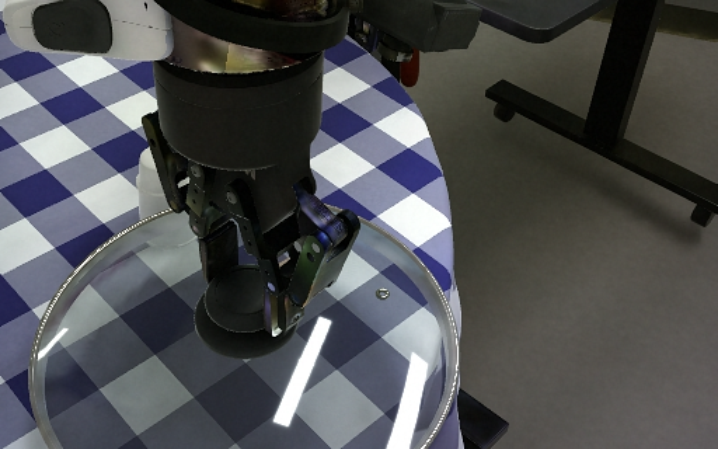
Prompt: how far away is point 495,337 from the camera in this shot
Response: 1.60 m, roughly.

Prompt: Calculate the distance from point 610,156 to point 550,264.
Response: Looks like 0.29 m.

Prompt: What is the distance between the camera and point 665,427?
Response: Its depth is about 1.47 m.

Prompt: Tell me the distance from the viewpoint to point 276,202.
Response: The camera is 0.38 m from point 276,202.

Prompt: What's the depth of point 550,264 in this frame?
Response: I'd say 1.76 m.

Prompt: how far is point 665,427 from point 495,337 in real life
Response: Best guess: 0.34 m.

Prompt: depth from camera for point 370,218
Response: I'd estimate 0.65 m.

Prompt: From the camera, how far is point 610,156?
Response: The camera is 1.85 m from point 610,156.

